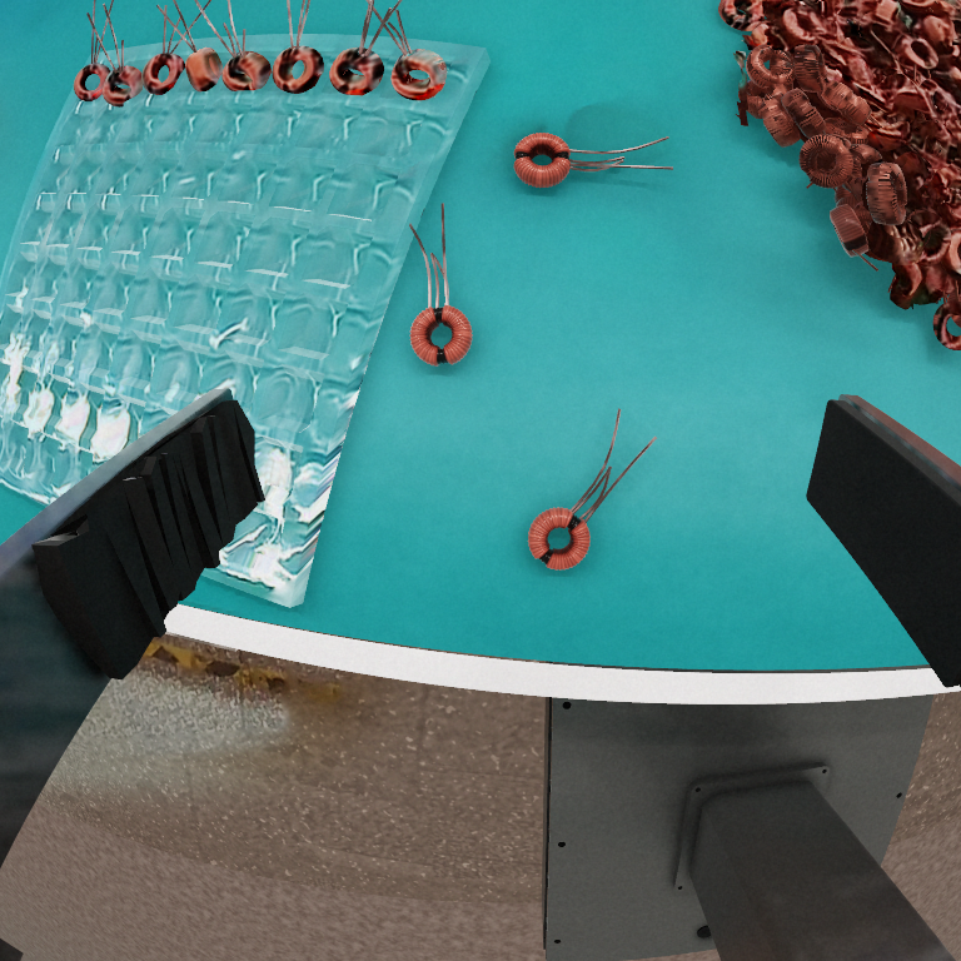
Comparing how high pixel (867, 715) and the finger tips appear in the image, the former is lower.
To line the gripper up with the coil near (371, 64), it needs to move 78 millimeters to the left.
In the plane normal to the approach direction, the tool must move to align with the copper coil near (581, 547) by 20 millimeters to the right and 101 millimeters down.
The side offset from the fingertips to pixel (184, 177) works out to 186 millimeters to the left.
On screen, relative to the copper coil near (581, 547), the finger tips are higher.
